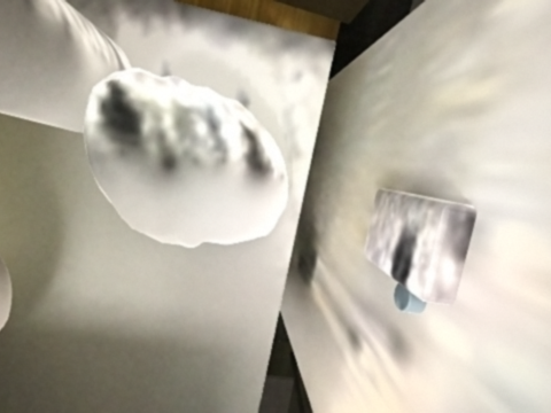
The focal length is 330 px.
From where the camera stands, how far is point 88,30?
0.179 meters

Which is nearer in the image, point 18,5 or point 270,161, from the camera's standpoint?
point 18,5

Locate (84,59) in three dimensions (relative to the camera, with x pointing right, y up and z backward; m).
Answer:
(-0.099, 0.076, -0.169)

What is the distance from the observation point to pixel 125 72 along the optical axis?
173 millimetres

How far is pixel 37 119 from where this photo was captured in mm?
182

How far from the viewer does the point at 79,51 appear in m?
0.164

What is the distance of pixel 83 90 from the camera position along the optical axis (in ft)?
0.584

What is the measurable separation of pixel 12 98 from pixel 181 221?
100 mm

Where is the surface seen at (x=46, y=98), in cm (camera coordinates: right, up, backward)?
(-11.2, 5.2, -15.8)

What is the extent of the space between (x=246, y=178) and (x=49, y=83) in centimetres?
11.3

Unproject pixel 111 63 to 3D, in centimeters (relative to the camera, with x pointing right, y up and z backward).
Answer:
(-10.2, 8.8, -20.2)

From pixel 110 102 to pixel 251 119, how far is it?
3.43 inches

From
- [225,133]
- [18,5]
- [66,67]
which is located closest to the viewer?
[18,5]

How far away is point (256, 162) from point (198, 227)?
57 millimetres

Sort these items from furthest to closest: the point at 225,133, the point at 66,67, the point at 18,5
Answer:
the point at 225,133
the point at 66,67
the point at 18,5

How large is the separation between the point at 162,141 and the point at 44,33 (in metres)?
0.066

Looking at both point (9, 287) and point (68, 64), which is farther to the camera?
point (9, 287)

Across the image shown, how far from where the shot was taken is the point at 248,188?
218mm

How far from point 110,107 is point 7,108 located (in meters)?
0.044

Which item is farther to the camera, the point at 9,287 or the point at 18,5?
the point at 9,287

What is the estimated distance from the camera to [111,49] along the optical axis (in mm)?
207

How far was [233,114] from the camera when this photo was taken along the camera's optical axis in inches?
8.20

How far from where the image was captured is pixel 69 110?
0.601 ft
